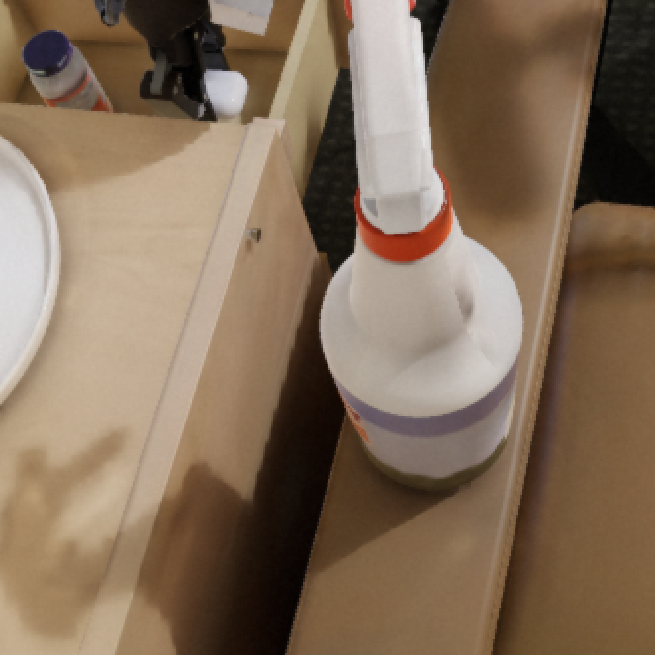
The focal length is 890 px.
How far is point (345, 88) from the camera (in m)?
1.47
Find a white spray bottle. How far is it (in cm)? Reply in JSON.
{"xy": [398, 355], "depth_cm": 35.2}
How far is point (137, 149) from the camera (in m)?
0.59
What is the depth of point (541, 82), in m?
0.58
